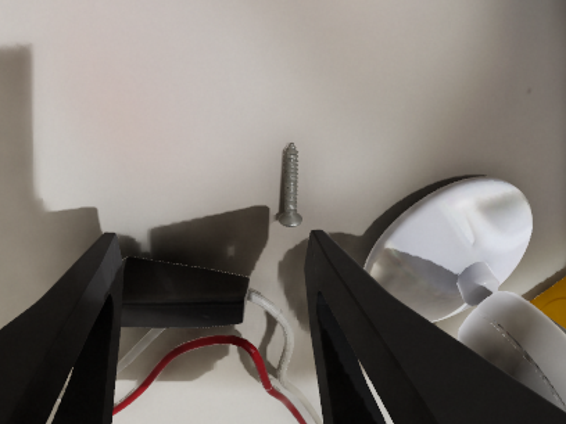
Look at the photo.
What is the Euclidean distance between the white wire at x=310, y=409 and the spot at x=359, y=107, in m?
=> 0.147
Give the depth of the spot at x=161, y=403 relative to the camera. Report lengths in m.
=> 0.197
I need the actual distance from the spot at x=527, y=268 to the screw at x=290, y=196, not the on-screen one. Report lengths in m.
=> 0.112
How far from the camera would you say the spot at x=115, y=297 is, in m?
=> 0.102
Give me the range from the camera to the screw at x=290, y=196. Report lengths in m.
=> 0.127
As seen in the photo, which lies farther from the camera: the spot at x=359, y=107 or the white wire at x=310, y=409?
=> white wire at x=310, y=409
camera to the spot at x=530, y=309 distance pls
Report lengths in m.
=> 0.087
